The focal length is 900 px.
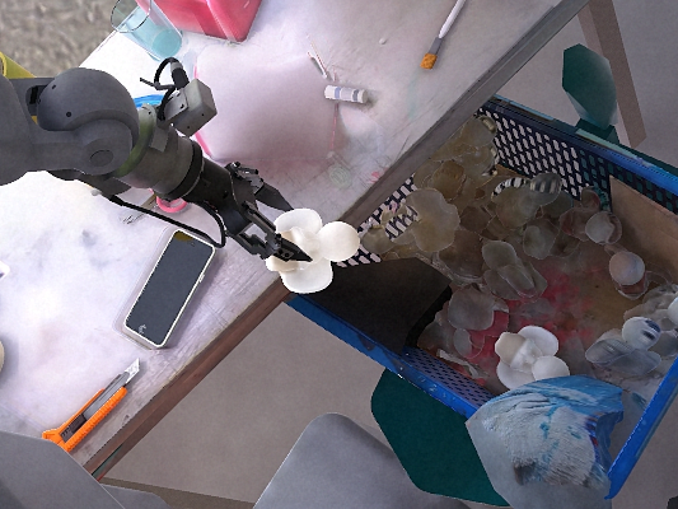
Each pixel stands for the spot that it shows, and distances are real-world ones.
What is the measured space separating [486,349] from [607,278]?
0.673 feet

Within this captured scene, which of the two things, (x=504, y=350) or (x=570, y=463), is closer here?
(x=570, y=463)

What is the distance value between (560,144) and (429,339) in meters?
0.362

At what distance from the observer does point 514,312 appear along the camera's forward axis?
1.370 m

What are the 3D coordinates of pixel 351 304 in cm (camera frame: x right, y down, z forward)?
(1.9, 7.5, 134.4)

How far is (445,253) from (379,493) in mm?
442

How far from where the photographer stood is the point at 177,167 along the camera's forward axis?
35.33 inches

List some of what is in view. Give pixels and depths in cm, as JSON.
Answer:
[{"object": "clear drinking glass", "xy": [126, 18], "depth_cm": 136.4}]

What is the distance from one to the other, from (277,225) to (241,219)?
0.123 m

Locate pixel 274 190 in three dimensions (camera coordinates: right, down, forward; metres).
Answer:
(-0.076, -0.075, 1.058)

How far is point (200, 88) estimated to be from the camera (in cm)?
86.9

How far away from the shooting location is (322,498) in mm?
1579

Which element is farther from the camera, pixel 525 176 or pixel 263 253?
pixel 525 176

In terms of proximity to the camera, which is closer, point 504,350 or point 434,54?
point 434,54

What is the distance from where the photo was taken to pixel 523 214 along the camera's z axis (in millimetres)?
1352

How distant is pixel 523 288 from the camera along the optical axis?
1299 millimetres

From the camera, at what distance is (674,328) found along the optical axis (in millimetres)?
1247

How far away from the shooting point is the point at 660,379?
125.6cm
